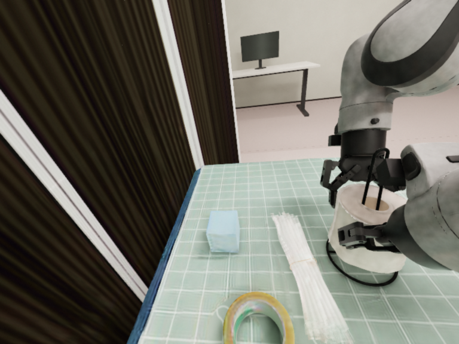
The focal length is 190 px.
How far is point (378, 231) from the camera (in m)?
0.247
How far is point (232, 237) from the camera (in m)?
0.413
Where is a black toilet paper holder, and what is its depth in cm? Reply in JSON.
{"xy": [360, 282], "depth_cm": 35.4}
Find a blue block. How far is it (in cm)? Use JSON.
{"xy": [226, 239], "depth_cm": 41.9}
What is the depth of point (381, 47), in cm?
24.7
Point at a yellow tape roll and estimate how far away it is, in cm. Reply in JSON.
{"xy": [242, 304], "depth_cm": 31.1}
